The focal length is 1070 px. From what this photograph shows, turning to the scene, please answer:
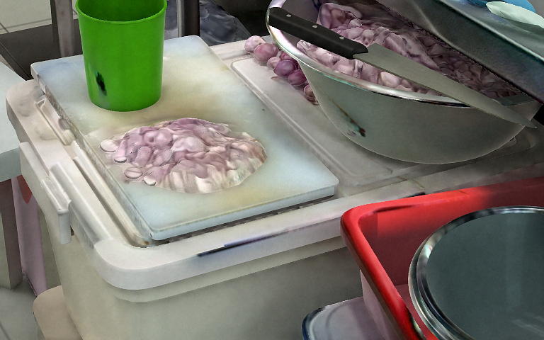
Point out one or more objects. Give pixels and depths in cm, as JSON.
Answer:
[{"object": "pink shallot", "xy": [272, 51], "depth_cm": 131.4}, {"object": "knife", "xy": [349, 49], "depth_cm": 106.1}, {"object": "white cutting board", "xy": [304, 180], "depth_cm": 108.1}]

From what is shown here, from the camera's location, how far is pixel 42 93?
1.25 m

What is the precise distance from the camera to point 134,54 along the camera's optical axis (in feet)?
3.76

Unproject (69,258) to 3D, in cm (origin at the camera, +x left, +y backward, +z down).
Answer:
(23.4, -123.4, 10.2)

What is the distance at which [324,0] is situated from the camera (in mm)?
1239

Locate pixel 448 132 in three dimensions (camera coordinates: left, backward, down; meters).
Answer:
(-0.174, -1.057, -0.038)

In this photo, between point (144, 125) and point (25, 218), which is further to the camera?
point (25, 218)

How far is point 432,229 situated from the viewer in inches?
40.72

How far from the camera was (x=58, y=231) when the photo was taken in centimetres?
106.9

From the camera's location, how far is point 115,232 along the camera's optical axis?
3.336 feet

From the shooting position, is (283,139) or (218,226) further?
(283,139)

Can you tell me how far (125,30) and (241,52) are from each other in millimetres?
257

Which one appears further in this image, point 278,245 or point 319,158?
point 319,158

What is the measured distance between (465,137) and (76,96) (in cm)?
44.0

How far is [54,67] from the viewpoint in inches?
49.81

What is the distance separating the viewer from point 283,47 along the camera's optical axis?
1084 millimetres

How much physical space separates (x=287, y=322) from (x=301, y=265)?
0.08 metres

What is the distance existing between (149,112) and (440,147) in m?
0.33
